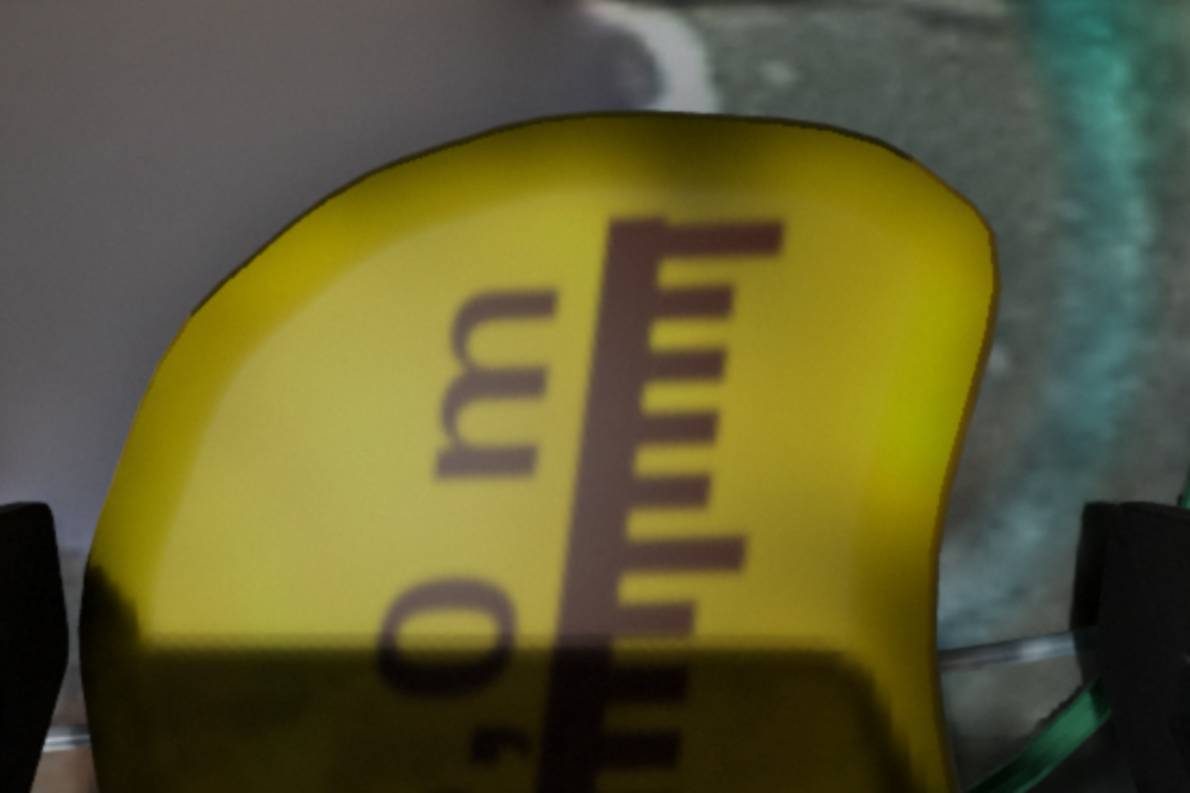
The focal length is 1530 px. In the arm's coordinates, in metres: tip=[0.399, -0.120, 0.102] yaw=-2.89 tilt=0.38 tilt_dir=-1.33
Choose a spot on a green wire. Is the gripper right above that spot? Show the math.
Green wire: pixel (1088, 706)
Going straight down, the gripper lands at: (579, 540)
Offset right in the image ≈ 0.047 m
Offset up in the image ≈ -0.014 m
Image right, in the arm's axes = (cos(yaw), sin(yaw)) = (cos(-2.89), sin(-2.89)) = (-0.969, -0.249)
Image up, in the arm's axes = (-sin(yaw), cos(yaw)) = (0.249, -0.969)
Move = offset right · image right + offset up · image up = 0.047 · (-0.969, -0.249) + (-0.014) · (0.249, -0.969) = (-0.049, 0.002) m
New position = tip + move = (0.399, -0.120) + (-0.049, 0.002) = (0.350, -0.118) m
Distance to move = √((-0.049)² + 0.002²) = 0.049 m
Lined up (within 0.02 m)? 0.049 ≥ 0.02, so no
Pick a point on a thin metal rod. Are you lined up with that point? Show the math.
Thin metal rod: pixel (946, 665)
Going straight down, the gripper lands at: (579, 540)
Offset right in the image ≈ 0.035 m
Offset up in the image ≈ -0.011 m
Image right, in the arm's axes = (cos(yaw), sin(yaw)) = (cos(-2.89), sin(-2.89)) = (-0.969, -0.249)
Image up, in the arm's axes = (-sin(yaw), cos(yaw)) = (0.249, -0.969)
Move = offset right · image right + offset up · image up = 0.035 · (-0.969, -0.249) + (-0.011) · (0.249, -0.969) = (-0.037, 0.002) m
New position = tip + move = (0.399, -0.120) + (-0.037, 0.002) = (0.362, -0.118) m
Distance to move = √((-0.037)² + 0.002²) = 0.037 m
Lined up (within 0.02 m)? 0.037 ≥ 0.02, so no
